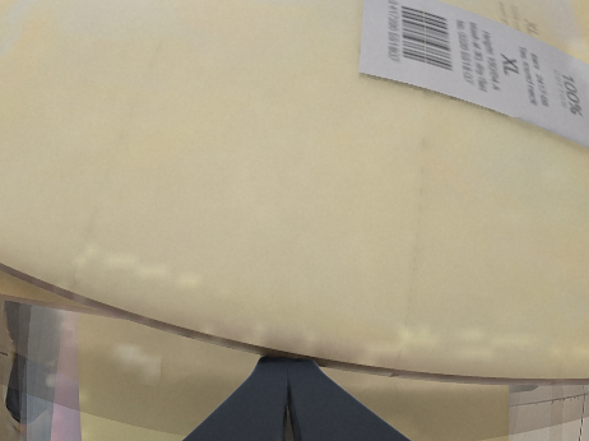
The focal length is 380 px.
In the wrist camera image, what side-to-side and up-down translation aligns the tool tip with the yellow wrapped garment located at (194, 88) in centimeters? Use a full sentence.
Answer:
The planar move that aligns the end effector with the yellow wrapped garment located at (194, 88) is 2.5 cm to the left and 7.2 cm up.
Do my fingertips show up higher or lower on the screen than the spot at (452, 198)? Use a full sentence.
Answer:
In the photo, the fingertips appear lower than the spot at (452, 198).
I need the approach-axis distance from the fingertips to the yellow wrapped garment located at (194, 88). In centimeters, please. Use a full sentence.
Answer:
The approach depth from the fingertips to the yellow wrapped garment located at (194, 88) is about 1.7 cm.
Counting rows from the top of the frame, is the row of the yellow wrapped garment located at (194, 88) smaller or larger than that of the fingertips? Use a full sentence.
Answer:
The row number is smaller for the yellow wrapped garment located at (194, 88).
